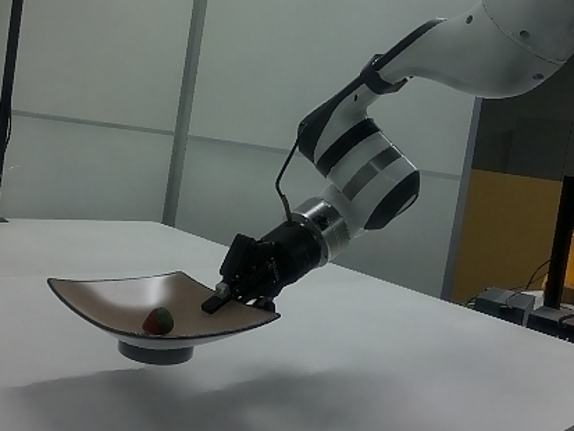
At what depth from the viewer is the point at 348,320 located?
1200mm

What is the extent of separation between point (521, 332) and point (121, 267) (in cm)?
87.0

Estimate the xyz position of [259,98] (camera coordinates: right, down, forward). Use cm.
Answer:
(-10.1, -41.4, 206.9)

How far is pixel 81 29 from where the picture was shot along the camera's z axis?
1741 mm

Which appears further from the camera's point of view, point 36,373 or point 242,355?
point 242,355

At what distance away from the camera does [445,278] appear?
79.27 inches

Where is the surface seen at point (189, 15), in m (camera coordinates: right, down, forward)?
(-0.349, -0.715, 2.058)

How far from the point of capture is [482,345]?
1.205m

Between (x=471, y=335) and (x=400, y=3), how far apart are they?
1.162 m

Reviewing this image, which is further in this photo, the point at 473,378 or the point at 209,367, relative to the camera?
the point at 473,378

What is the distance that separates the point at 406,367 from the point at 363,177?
1.189 ft

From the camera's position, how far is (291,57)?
6.683ft

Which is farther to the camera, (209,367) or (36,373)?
(209,367)

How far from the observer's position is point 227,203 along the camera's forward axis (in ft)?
6.966

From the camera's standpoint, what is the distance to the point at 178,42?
2.044m

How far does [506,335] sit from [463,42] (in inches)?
32.11

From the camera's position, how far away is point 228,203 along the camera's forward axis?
212.2 cm
